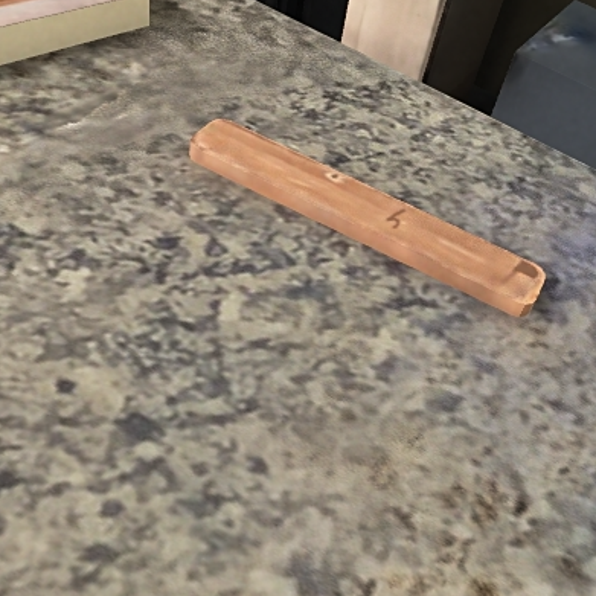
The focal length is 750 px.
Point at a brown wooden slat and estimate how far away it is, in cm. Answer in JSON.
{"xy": [386, 233], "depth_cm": 23.7}
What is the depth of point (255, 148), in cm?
25.1
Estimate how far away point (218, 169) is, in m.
0.25
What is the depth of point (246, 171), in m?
0.24
